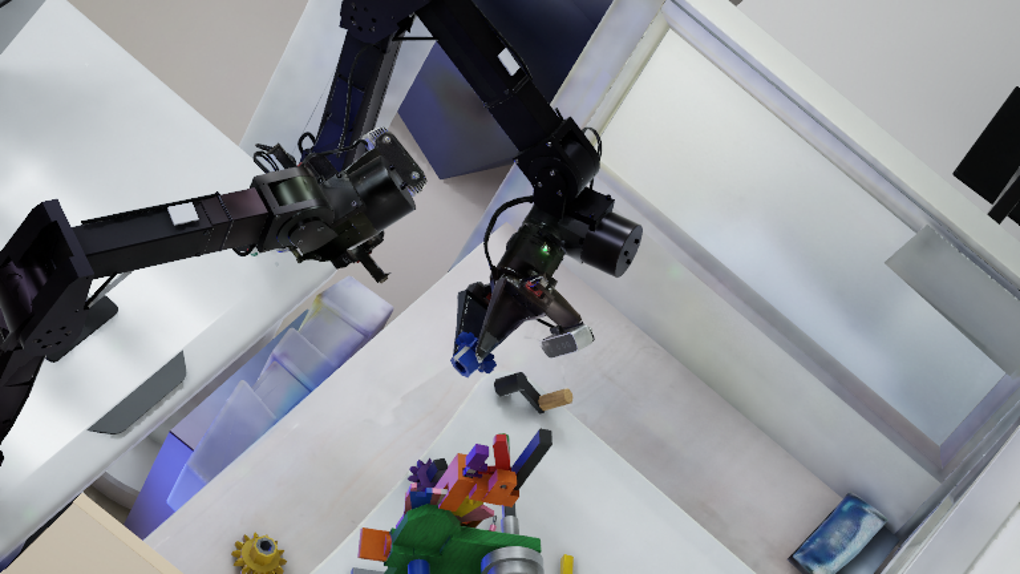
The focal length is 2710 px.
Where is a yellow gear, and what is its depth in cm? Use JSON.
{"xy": [258, 552], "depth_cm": 277.5}
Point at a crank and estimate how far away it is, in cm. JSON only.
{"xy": [509, 382], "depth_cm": 295.2}
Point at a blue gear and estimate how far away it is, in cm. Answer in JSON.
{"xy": [465, 366], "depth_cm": 275.1}
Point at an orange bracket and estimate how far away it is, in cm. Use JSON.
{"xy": [515, 480], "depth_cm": 258.0}
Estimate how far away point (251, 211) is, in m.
2.445
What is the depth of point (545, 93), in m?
4.039
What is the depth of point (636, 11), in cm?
291.7
